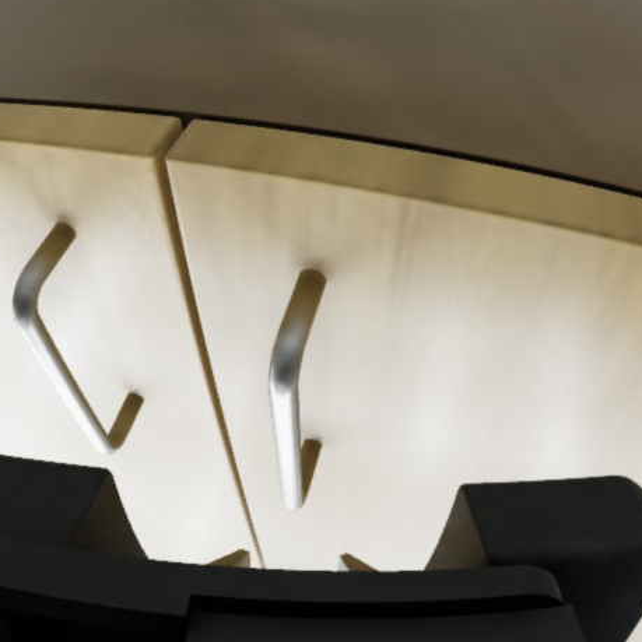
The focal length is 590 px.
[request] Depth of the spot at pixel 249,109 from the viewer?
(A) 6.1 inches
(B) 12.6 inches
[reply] (A)
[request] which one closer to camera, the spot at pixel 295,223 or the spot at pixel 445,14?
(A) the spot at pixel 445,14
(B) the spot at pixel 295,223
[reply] (B)
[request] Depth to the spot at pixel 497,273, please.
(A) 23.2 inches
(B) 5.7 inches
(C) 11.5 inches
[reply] (B)
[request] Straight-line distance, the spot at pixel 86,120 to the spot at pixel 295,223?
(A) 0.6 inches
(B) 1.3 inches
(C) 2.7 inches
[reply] (C)
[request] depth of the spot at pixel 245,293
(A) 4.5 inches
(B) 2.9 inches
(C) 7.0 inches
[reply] (C)
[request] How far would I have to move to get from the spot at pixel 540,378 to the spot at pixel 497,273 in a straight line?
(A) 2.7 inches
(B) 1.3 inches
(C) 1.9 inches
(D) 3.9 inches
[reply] (C)
